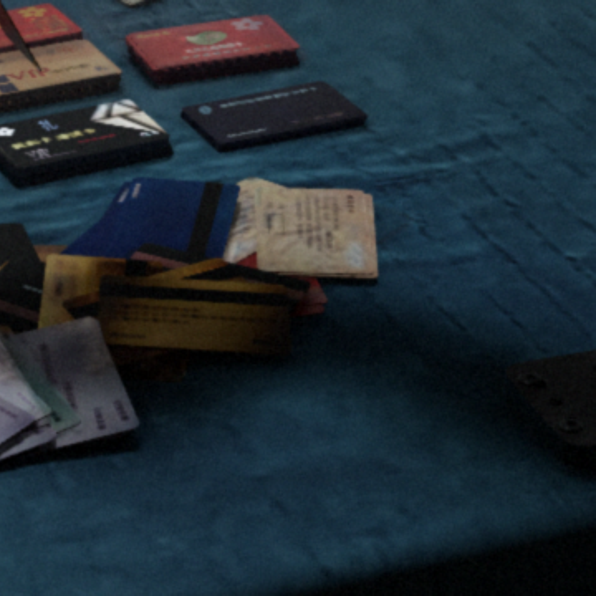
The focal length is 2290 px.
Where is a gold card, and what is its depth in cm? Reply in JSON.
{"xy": [131, 310], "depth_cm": 102.8}
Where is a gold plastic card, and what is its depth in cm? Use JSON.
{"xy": [14, 38], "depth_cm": 100.6}
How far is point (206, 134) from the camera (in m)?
1.215
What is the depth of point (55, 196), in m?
1.162
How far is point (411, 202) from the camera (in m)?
1.143
